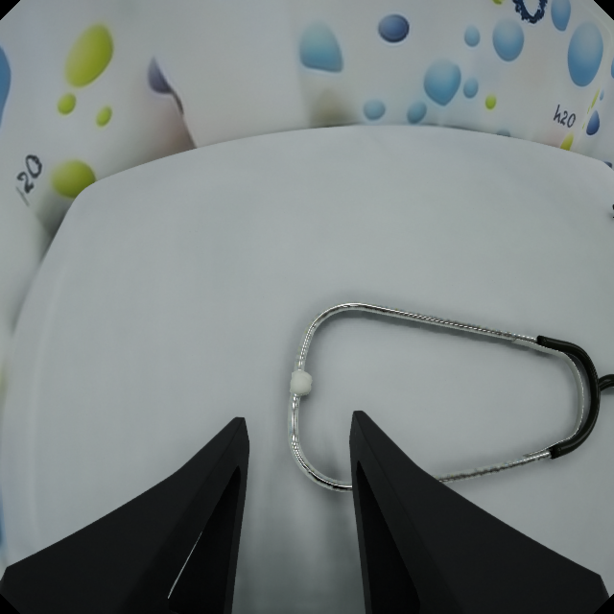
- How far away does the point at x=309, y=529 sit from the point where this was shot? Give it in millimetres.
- 93 millimetres.
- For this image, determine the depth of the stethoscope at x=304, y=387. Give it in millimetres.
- I'd say 117 millimetres.
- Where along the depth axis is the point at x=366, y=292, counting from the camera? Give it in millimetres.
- 155 millimetres, roughly.
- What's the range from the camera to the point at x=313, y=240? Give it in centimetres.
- Depth: 17.6 centimetres.
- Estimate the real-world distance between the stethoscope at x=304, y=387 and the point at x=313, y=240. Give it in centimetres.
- About 9.5 centimetres apart.
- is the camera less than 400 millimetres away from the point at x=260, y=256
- Yes
